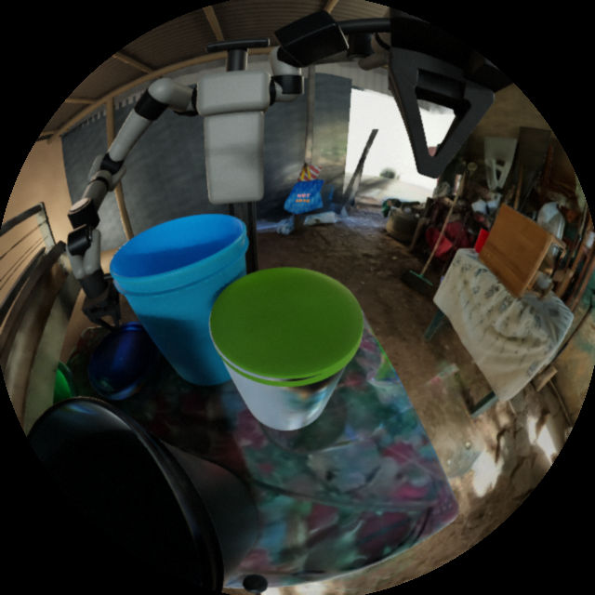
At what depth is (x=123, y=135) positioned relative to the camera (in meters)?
0.294

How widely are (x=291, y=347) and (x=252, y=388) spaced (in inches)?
1.90

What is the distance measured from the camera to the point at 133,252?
0.756 ft

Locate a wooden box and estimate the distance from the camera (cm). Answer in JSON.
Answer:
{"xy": [525, 252], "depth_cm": 54.9}

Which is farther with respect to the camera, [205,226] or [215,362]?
[205,226]

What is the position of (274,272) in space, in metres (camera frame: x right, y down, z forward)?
(-0.024, -0.026, 0.221)

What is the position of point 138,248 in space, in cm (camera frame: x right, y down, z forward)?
(-23.2, -7.1, 23.9)

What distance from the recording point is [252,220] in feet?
2.365

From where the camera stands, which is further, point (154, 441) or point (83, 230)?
point (83, 230)

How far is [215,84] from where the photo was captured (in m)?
0.304

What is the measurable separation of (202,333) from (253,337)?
10.1 cm

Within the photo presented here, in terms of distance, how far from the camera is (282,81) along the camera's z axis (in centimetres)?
34.7

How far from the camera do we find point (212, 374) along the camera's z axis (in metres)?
0.274

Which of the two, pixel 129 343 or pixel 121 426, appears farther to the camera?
pixel 129 343

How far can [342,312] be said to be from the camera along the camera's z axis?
177mm

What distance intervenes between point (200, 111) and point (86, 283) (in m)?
0.491

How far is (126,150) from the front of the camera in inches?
13.41

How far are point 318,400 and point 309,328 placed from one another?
0.248 ft

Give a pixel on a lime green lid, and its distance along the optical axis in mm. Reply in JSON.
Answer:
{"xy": [297, 319], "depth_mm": 169}
